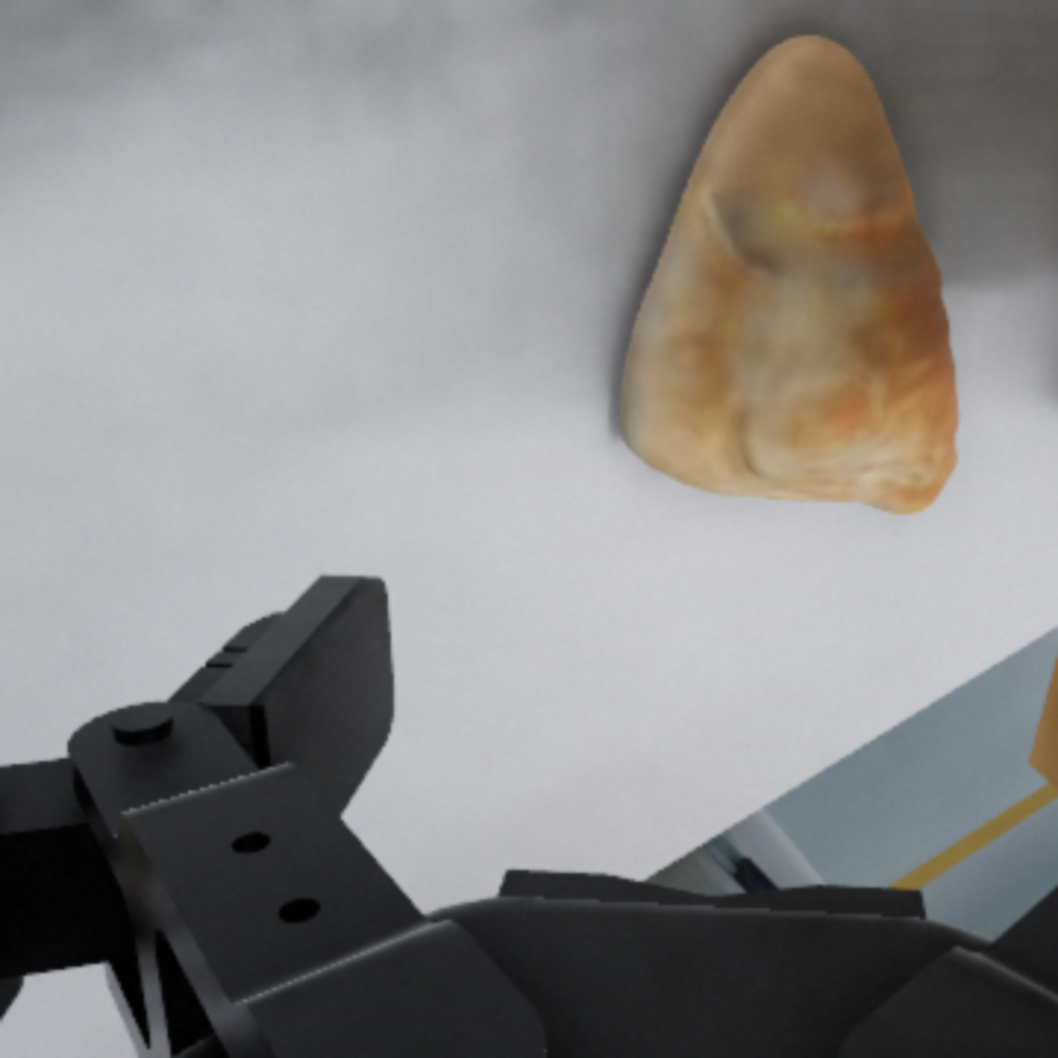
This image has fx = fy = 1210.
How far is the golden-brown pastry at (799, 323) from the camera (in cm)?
32.3
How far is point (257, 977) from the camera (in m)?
0.069
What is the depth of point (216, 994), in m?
0.070
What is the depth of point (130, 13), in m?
0.235
